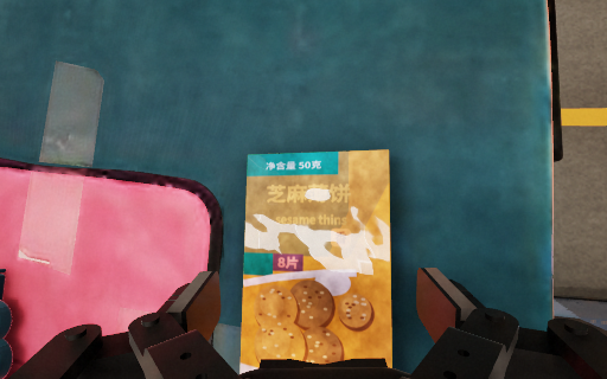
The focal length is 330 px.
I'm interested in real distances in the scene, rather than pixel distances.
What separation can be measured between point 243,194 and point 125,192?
93mm

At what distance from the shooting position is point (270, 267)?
0.627 feet

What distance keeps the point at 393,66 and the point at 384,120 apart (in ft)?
0.12

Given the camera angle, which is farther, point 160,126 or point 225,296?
point 160,126

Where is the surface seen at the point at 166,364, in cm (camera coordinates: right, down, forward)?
(-3.0, 3.8, 7.1)

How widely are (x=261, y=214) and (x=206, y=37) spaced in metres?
0.15

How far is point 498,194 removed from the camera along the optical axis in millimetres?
192

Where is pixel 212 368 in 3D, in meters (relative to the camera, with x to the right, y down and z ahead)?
(-0.019, 0.038, 0.069)

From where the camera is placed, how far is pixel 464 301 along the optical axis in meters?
0.11

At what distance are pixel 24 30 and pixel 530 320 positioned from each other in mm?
442

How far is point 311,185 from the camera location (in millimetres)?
191

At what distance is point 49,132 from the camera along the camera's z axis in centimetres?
27.0

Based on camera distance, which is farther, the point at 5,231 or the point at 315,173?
the point at 5,231

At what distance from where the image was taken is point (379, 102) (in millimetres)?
214

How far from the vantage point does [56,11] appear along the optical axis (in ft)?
0.93

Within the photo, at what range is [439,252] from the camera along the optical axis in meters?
0.20

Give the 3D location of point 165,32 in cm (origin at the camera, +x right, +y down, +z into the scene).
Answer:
(-10.8, -12.3, 25.7)

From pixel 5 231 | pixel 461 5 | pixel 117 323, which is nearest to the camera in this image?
pixel 461 5

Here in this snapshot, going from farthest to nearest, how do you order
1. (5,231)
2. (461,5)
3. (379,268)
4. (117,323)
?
(5,231) > (117,323) > (461,5) > (379,268)

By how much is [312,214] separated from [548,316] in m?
0.14

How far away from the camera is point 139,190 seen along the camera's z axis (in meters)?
0.24

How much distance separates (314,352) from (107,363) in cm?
11.6

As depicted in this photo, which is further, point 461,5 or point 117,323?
point 117,323
